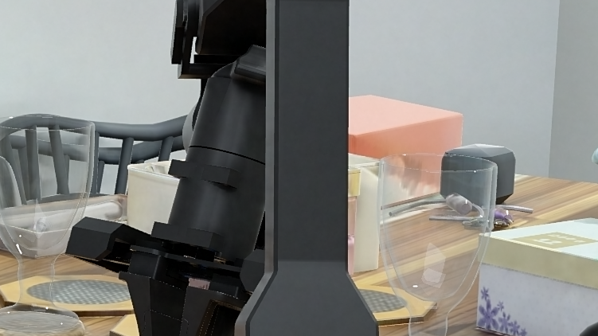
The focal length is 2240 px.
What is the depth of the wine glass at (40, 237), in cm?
180.6
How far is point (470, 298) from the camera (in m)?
1.916
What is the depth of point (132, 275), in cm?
140.7
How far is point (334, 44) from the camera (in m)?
1.154
